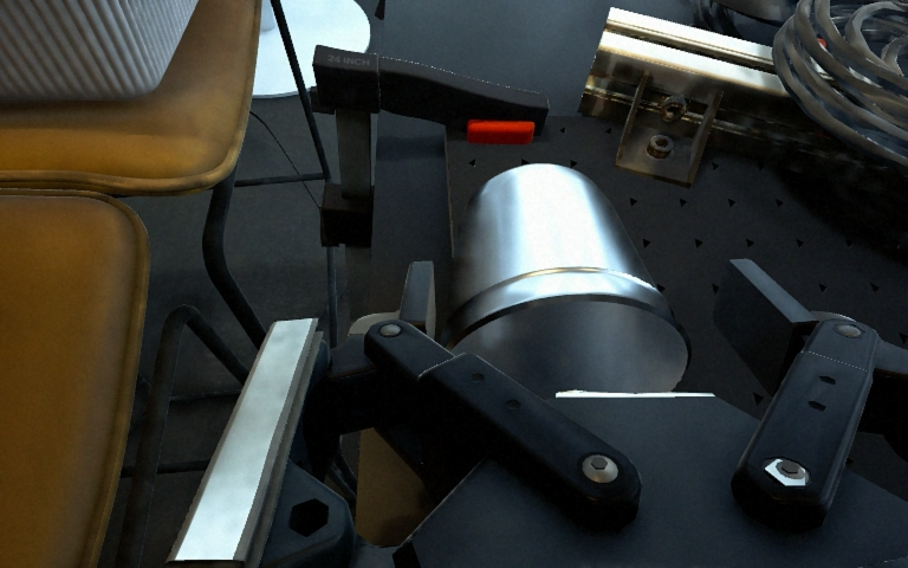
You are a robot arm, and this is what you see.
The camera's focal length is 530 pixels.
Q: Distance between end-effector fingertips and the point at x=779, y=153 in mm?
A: 176
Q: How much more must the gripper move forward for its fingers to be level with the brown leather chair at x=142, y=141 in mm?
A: 99
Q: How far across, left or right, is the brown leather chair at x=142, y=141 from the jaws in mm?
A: left: 191
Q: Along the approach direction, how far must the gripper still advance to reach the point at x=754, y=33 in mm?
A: 259
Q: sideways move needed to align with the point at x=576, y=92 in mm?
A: right: 30
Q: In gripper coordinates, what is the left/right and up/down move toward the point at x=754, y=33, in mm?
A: right: 163, up: 59
